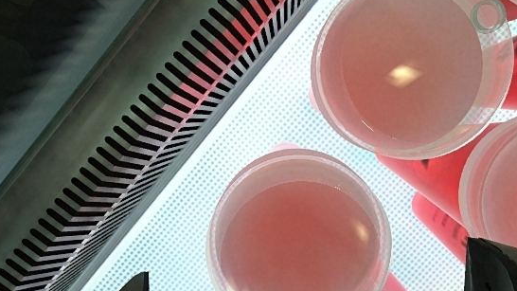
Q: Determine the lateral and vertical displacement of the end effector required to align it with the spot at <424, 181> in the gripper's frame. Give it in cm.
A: right 10.2, then up 1.8
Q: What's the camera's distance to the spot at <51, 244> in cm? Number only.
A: 20.2
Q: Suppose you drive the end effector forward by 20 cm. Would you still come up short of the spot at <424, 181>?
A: no
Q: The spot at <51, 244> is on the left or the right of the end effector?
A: left
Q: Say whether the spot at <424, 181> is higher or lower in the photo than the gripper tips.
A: higher
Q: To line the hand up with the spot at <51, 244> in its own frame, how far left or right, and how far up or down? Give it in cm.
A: left 21.4, then down 4.6
